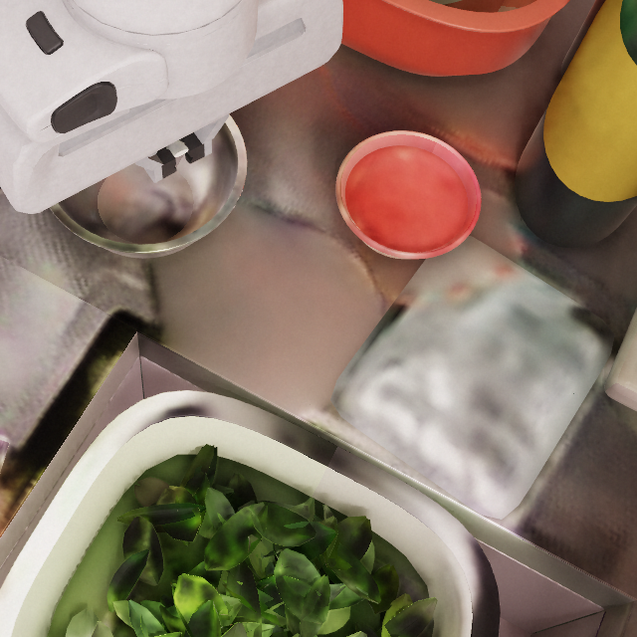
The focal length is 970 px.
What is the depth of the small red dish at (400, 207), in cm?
64.9
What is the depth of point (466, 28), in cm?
60.8
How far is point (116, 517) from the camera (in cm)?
63.0
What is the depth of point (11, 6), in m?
0.425
